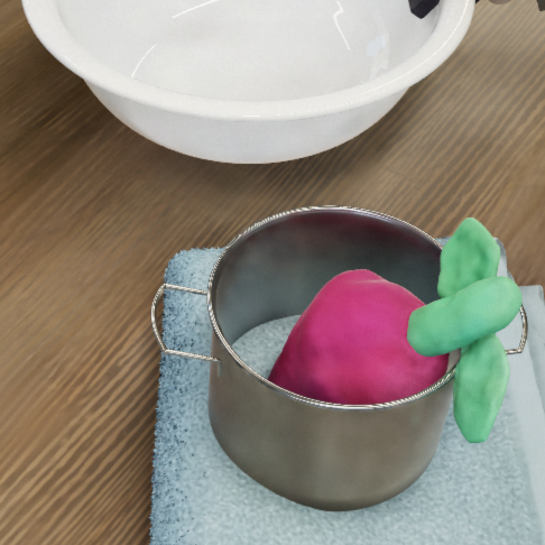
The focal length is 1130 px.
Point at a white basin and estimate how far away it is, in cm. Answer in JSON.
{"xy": [225, 17], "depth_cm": 60.8}
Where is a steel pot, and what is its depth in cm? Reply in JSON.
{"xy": [370, 454], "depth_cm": 38.8}
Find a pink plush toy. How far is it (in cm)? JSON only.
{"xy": [338, 335], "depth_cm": 39.2}
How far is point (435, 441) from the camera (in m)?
0.417
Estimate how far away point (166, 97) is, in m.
0.459
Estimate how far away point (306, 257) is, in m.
0.445
